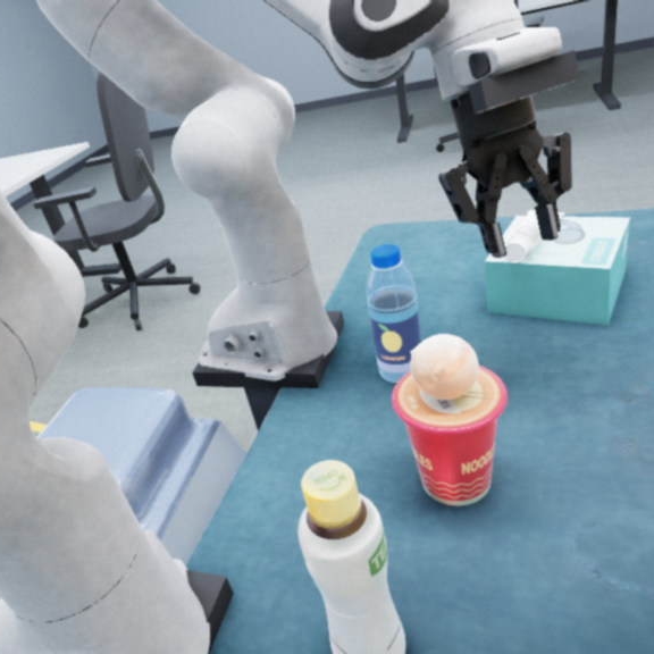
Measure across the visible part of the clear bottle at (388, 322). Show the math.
Real size ≈ 6.2 cm
Edge pixels: (371, 325), (418, 317)
Size in the image = √((418 − 371)² + (325 − 317)²) = 48 px
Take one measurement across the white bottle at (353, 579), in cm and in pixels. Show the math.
Real size ≈ 5.3 cm
Edge pixels: (318, 588), (387, 572)
Size in the image = √((387 − 318)² + (588 − 572)²) = 71 px
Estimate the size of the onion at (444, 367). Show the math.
Real size ≈ 6.2 cm
Edge pixels: (420, 343), (468, 390)
Size in the image = √((468 − 420)² + (390 − 343)²) = 67 px
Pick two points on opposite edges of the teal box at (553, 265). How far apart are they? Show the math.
Real size ≈ 21.1 cm
Edge pixels: (486, 259), (625, 272)
Size in the image = √((625 − 486)² + (272 − 259)²) = 140 px
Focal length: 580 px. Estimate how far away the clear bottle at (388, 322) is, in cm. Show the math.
Depth = focal length × real size ÷ size in the image = 580 × 6.2 ÷ 48 = 74.9 cm
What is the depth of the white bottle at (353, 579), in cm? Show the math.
Depth = focal length × real size ÷ size in the image = 580 × 5.3 ÷ 71 = 43.3 cm
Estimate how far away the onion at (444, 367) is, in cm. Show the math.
Depth = focal length × real size ÷ size in the image = 580 × 6.2 ÷ 67 = 53.7 cm
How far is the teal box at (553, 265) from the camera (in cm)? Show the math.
Depth = focal length × real size ÷ size in the image = 580 × 21.1 ÷ 140 = 87.4 cm
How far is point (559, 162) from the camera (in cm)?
60.1
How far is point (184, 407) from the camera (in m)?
0.885
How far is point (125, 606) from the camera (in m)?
0.441
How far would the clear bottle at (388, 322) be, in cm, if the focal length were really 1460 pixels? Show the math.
Depth = focal length × real size ÷ size in the image = 1460 × 6.2 ÷ 48 = 188.6 cm
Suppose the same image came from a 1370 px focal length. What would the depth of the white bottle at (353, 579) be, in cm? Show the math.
Depth = focal length × real size ÷ size in the image = 1370 × 5.3 ÷ 71 = 102.3 cm
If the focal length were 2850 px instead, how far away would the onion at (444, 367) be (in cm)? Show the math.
Depth = focal length × real size ÷ size in the image = 2850 × 6.2 ÷ 67 = 263.7 cm
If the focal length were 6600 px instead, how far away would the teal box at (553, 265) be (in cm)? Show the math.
Depth = focal length × real size ÷ size in the image = 6600 × 21.1 ÷ 140 = 994.7 cm
